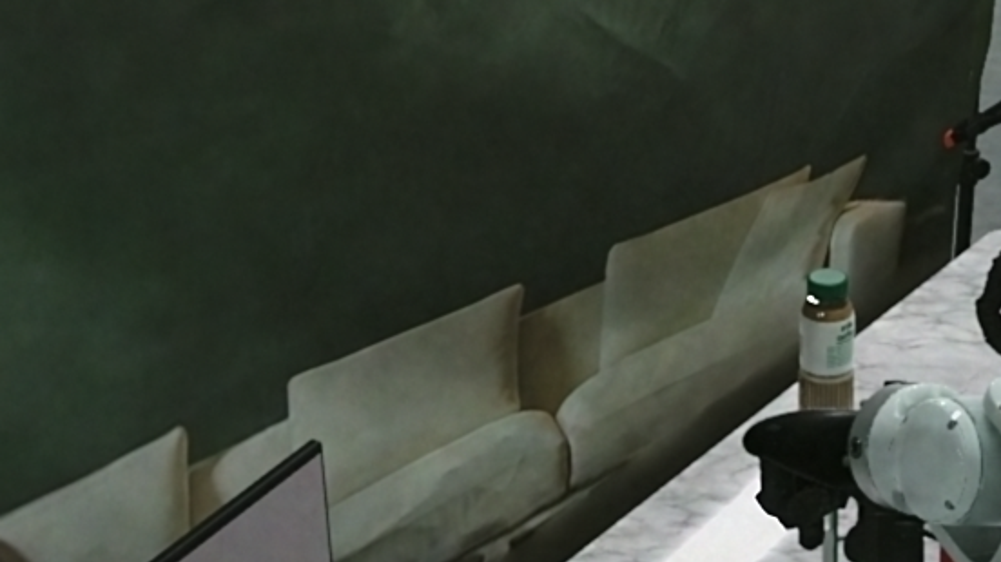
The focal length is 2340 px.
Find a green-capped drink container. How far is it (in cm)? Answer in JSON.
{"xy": [827, 361], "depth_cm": 224.5}
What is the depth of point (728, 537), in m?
2.136
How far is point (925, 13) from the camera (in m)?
2.698
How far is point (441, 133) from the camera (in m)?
2.136
